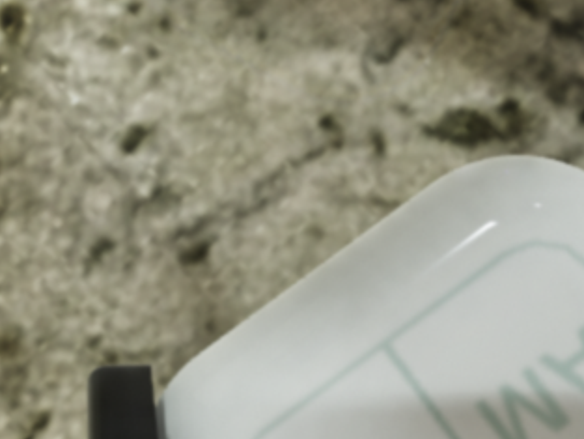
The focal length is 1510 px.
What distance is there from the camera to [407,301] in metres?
0.152

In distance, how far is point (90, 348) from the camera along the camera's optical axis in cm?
21.7

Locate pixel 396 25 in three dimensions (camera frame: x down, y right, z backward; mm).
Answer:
(-28, 15, -224)

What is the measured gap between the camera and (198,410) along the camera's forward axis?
15.2 centimetres

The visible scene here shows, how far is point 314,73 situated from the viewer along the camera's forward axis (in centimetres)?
22.2

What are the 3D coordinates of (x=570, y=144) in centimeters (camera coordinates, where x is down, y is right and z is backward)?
(-1.1, 4.0, -22.5)

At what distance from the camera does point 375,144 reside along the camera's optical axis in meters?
0.223

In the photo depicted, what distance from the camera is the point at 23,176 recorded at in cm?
21.8

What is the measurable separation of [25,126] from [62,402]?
0.133 feet

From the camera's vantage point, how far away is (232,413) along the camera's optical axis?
151mm

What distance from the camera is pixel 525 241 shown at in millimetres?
153

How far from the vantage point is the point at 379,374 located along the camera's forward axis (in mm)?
151

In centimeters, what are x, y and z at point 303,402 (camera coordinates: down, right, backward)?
(1.8, 0.1, -15.1)
